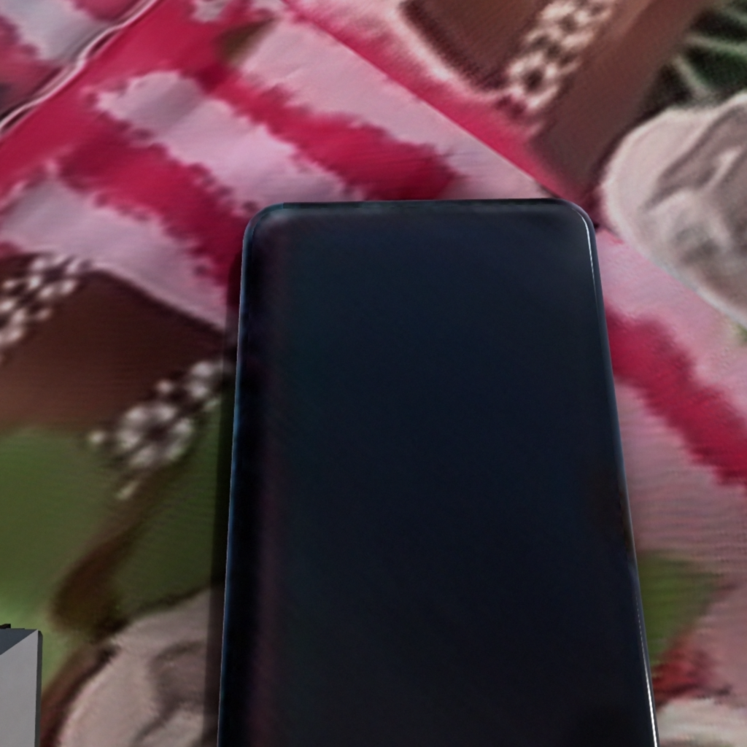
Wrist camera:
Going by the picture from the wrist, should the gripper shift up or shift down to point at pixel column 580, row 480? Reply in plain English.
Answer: In the camera picture, the vertical way to aim at pixel column 580, row 480 is up.
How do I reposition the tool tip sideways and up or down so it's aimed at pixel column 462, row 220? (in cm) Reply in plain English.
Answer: The alignment correction needed for pixel column 462, row 220 in the gripper's own frame is 1.0 cm right and 7.9 cm up.
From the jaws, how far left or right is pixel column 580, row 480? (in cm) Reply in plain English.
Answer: Measured left/right from the fingertips, pixel column 580, row 480 sits 3.0 cm right.
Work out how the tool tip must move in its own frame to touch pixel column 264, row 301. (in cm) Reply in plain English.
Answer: In the end effector's frame, the offset from the fingertips to pixel column 264, row 301 is 3.2 cm left, 6.1 cm up and 2.2 cm forward.
